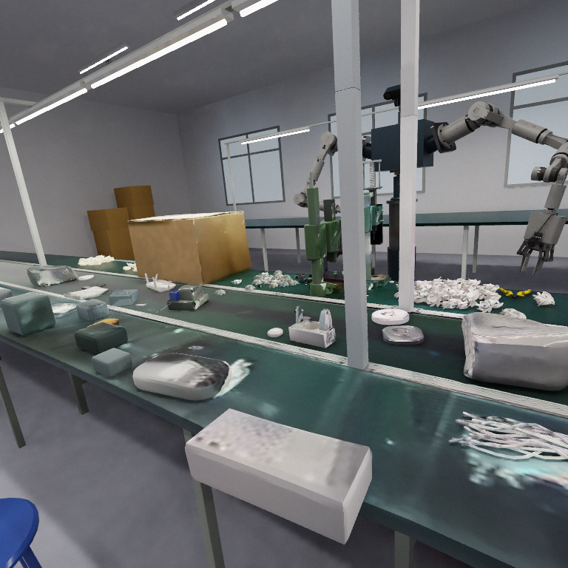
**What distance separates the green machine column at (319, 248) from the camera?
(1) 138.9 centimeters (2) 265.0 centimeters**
1

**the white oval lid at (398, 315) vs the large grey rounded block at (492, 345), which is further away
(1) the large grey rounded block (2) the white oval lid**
2

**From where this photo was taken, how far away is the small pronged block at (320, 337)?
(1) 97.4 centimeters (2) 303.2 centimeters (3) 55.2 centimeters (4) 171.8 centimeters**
1

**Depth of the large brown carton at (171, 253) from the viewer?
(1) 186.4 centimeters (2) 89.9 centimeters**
1

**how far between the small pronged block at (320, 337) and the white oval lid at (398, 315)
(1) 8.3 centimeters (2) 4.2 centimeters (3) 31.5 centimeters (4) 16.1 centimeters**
3

